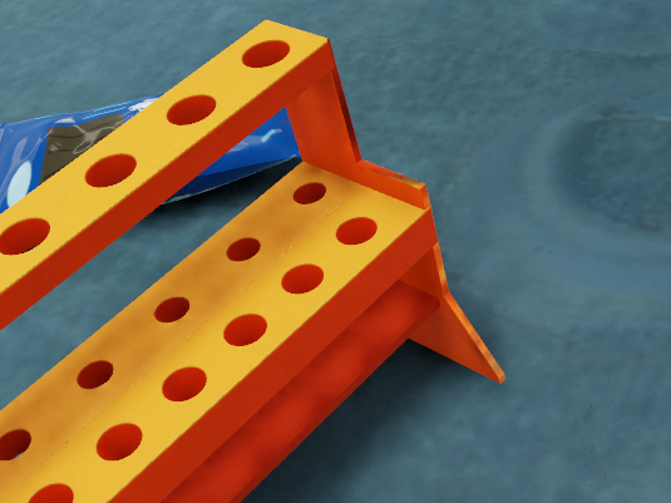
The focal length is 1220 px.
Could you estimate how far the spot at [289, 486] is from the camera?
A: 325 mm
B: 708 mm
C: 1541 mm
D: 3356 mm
A
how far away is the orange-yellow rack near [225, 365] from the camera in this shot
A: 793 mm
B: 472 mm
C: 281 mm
C
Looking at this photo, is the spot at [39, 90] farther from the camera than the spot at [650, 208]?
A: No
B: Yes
B
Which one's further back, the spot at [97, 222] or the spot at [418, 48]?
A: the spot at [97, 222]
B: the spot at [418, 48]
B
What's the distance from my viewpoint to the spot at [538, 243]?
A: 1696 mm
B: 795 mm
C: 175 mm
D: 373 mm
D
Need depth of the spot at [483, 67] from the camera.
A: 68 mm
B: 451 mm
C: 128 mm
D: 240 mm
B
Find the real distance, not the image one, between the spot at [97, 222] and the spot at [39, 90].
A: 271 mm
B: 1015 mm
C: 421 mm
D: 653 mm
A
